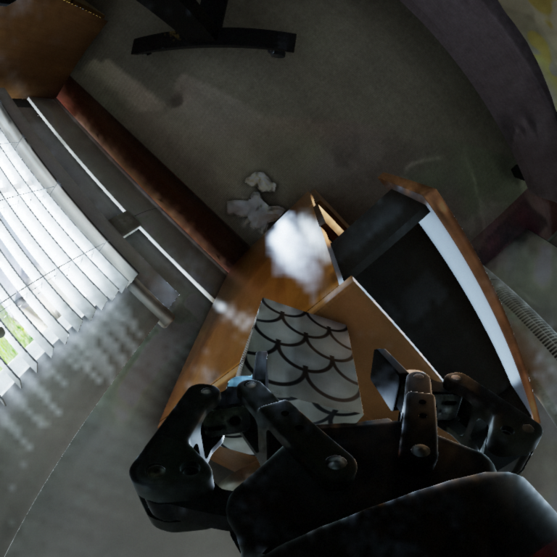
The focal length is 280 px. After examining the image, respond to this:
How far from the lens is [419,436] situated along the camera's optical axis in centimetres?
6.9

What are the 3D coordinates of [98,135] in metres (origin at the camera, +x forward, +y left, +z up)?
(0.961, 0.804, 0.642)

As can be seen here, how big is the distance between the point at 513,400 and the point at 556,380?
29.3 centimetres

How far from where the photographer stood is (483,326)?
547 millimetres

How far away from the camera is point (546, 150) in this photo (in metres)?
0.53

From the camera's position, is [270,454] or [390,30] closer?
[270,454]

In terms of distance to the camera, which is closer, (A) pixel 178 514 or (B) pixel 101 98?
(A) pixel 178 514

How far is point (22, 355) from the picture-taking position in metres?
0.31

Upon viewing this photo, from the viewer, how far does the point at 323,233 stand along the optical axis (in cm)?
52.3

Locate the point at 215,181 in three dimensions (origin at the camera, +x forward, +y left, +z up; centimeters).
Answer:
(103.4, 24.8, 37.9)

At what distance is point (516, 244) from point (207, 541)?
5.196 feet

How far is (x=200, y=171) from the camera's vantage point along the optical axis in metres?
1.02

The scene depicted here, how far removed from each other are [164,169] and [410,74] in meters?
1.05

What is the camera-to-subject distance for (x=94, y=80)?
0.83 m

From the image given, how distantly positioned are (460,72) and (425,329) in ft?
3.37

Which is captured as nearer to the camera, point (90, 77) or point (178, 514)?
point (178, 514)

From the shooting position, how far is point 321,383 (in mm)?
228

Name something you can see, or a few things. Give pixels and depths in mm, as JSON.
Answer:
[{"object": "blind slat", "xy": [81, 277], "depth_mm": 491}, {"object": "larger crumpled tissue", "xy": [257, 210], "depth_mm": 1039}, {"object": "smaller crumpled tissue", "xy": [264, 182], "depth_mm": 1002}]
